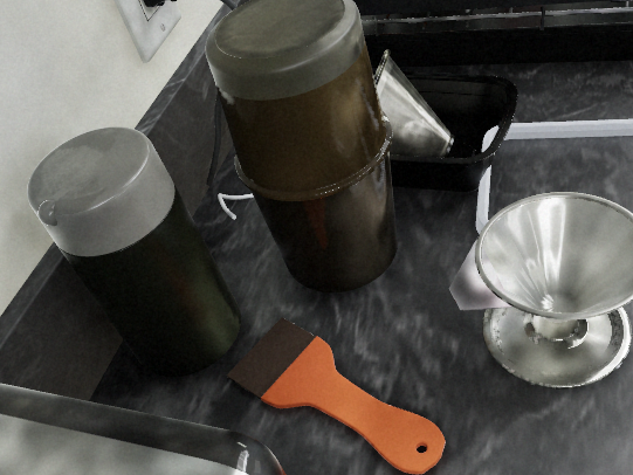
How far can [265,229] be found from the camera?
601 millimetres

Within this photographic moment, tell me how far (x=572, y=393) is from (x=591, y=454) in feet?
0.144

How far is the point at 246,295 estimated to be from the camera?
549 millimetres

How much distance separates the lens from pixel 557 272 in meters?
0.446

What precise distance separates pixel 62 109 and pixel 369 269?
0.258m

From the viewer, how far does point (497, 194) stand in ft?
1.861

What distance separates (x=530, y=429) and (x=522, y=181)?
0.239 metres

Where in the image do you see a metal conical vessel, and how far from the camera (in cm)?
(545, 243), 44.4 cm

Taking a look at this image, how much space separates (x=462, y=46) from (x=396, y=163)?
0.198 m

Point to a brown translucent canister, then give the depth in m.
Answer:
(324, 246), 0.483 m

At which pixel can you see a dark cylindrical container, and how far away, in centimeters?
(181, 331), 46.8 centimeters

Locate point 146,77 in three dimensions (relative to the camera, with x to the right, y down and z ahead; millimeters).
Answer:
(-147, -137, 585)

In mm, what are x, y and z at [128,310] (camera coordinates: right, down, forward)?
(-129, 51, 445)

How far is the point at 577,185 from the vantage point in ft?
1.820

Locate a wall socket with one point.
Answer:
(150, 20)

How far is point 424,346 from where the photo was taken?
47.4cm

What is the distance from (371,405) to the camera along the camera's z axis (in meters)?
0.441

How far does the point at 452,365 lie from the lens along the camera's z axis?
0.457 m
